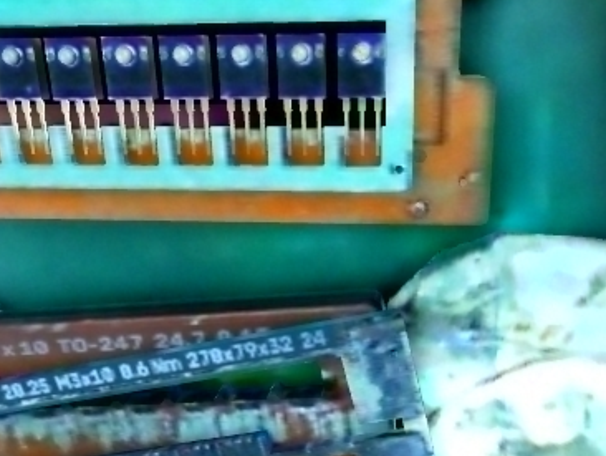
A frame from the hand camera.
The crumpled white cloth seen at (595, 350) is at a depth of 21.4 centimeters.
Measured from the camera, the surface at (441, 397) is 24.7 centimeters away.
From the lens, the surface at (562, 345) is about 22.2 centimeters away.
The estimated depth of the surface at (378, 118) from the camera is 19.6 centimeters.
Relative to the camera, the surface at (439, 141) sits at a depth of 19.8 centimeters.
